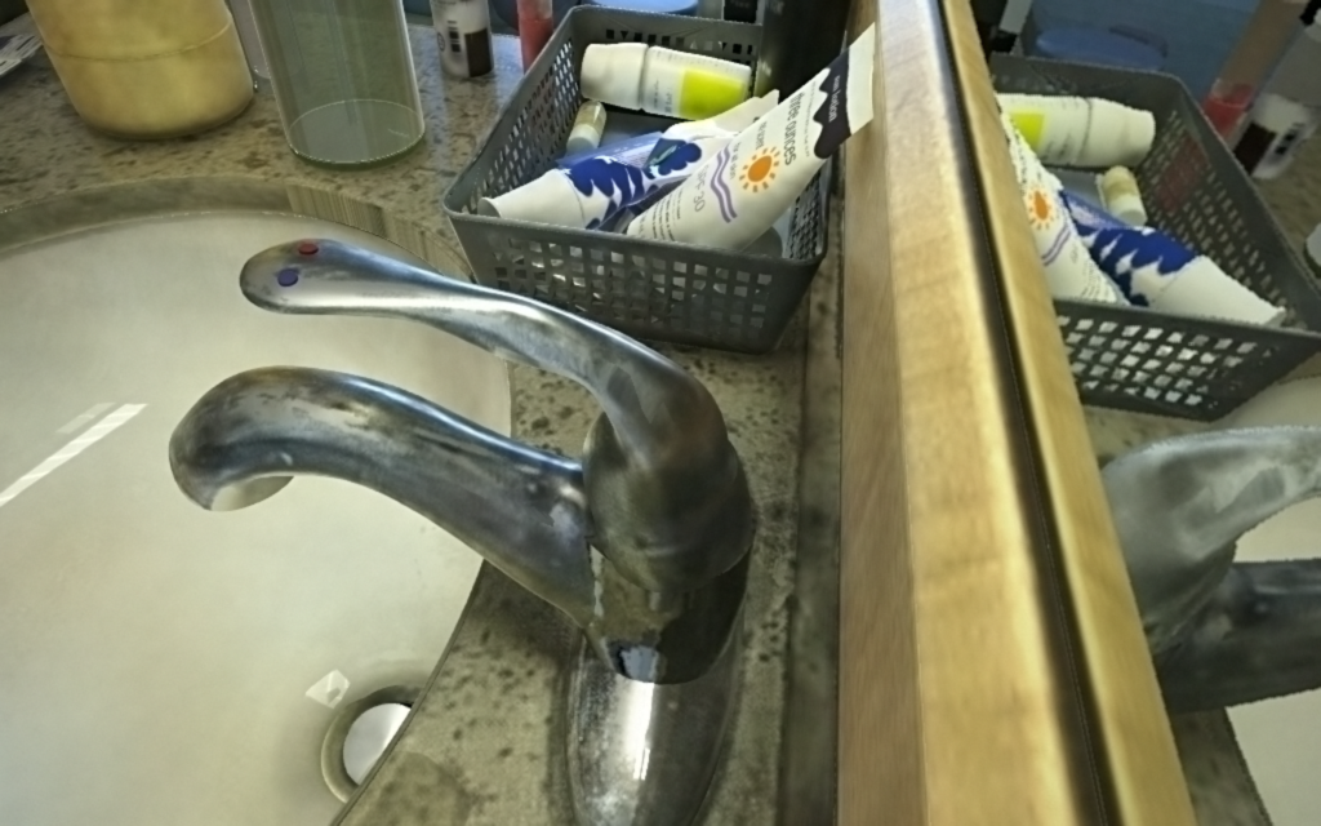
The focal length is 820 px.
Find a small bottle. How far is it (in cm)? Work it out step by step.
Pixel: (463, 57)
Endpoints: (436, 40), (491, 34)
Span in the image = sqrt((491 - 436)^2 + (40 - 34)^2) = 55 px
Physical span ≈ 3.5 cm
Depth = focal length * physical span / span in the image = 820 * 3.5 / 55 = 52.2 cm
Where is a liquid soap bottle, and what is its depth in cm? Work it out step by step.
Pixel: (332, 66)
Endpoints: (273, 92), (413, 66)
Span in the image = sqrt((413 - 273)^2 + (92 - 66)^2) = 142 px
Physical span ≈ 7.1 cm
Depth = focal length * physical span / span in the image = 820 * 7.1 / 142 = 41.0 cm
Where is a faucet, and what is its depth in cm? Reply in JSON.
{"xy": [665, 443], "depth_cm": 19.3}
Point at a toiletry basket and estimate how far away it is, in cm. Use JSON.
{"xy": [773, 306], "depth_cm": 32.6}
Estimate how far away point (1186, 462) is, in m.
0.084
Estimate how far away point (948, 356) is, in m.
0.148
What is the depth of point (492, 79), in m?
0.533
